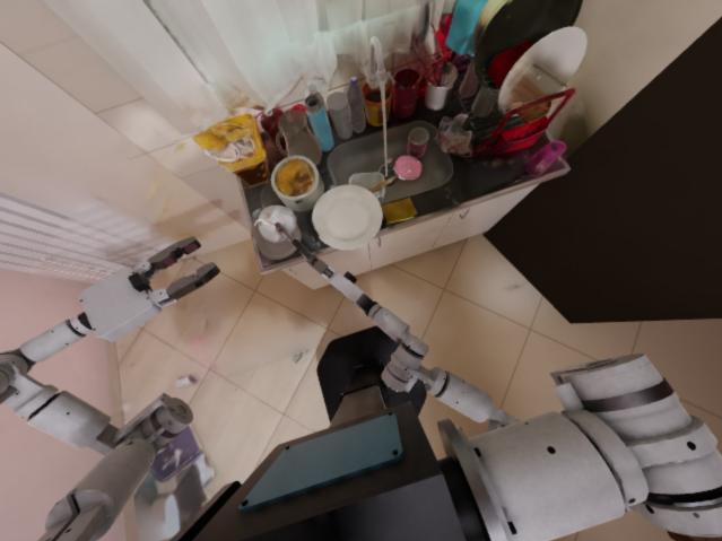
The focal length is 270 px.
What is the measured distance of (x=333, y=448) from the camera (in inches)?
16.12

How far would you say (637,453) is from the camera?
307 millimetres

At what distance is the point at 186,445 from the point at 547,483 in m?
1.986

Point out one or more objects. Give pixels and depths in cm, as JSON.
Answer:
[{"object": "pink cup", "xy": [417, 136], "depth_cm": 111.5}, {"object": "flat plate", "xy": [533, 66], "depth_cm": 75.7}, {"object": "white plate", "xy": [349, 224], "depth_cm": 97.1}, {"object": "white utensil holder", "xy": [437, 102], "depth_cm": 103.9}, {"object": "pot lid", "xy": [269, 218], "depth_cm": 98.7}, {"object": "patterned cloth", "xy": [459, 141], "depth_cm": 101.3}]

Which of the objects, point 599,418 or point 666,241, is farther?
point 666,241

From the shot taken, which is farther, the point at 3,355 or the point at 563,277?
the point at 563,277

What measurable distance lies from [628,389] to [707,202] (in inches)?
32.95

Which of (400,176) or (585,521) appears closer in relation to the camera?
(585,521)

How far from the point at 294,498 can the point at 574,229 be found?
4.583 ft

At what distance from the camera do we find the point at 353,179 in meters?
1.057

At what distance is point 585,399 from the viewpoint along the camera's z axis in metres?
0.359

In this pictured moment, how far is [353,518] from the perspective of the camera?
263mm

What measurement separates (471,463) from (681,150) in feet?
3.314

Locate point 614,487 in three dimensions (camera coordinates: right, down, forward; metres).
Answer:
(0.273, 0.234, 0.289)

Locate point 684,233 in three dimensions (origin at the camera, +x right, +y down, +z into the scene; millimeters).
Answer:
(1016, -119, 842)

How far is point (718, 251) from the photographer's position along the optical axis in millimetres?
801

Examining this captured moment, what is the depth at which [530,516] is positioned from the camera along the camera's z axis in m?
0.288

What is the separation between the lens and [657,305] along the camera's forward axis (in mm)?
1082
